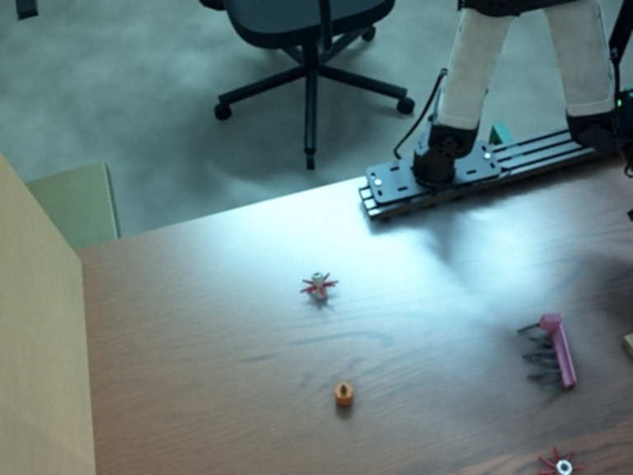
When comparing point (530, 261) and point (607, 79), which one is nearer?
point (607, 79)

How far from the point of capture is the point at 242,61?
232.7 centimetres

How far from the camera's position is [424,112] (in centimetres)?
91.7

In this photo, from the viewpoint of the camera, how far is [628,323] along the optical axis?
92.0 centimetres

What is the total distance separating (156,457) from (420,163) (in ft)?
1.766

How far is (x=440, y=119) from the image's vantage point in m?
0.889

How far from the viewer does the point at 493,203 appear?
1044 millimetres

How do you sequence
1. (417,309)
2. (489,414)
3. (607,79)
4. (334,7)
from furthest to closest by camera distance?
(334,7), (417,309), (489,414), (607,79)

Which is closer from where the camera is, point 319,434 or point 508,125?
point 319,434

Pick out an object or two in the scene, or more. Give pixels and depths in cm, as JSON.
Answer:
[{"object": "pink spiked bar", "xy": [550, 322], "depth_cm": 87.9}, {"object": "spiked cylinder", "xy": [320, 284], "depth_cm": 95.8}, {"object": "orange octagonal block", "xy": [343, 398], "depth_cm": 86.7}]

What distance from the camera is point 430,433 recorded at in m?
0.861

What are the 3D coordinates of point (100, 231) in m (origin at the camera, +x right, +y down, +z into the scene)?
(-0.351, -0.010, 1.084)

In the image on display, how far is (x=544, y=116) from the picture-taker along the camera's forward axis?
2.091 metres

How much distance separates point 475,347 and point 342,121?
133.9cm

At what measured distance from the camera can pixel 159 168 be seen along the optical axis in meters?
2.095

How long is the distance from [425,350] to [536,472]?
0.205 metres

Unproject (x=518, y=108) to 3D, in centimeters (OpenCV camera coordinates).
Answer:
(64.1, -40.9, 211.7)

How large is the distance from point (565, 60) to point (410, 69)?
4.993ft
